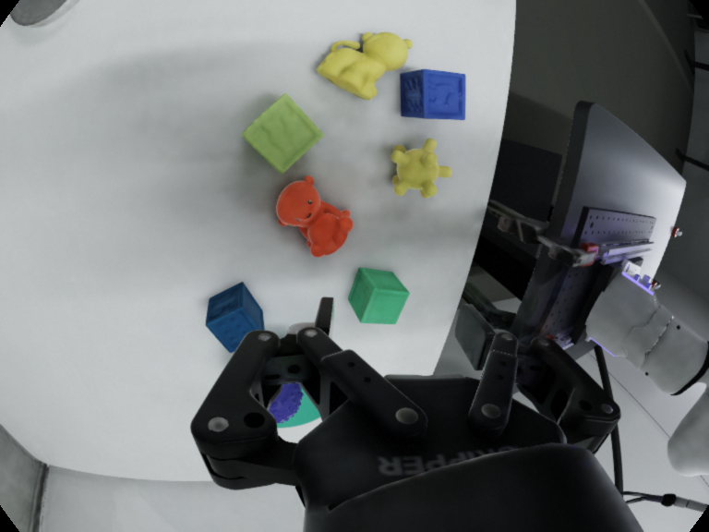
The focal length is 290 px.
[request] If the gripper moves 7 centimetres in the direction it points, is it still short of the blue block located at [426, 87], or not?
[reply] Yes.
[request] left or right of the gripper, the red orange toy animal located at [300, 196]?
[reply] Left.
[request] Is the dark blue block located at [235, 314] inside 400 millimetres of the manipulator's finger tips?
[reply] Yes.
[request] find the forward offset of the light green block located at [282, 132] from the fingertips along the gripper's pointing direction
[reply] Approx. 10.7 centimetres.
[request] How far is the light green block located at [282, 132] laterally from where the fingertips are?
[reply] 8.7 centimetres left.
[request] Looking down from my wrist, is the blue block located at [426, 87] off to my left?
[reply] No.
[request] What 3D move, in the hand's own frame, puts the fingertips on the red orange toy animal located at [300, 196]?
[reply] 7.8 centimetres left, 5.5 centimetres up, 14.4 centimetres forward.
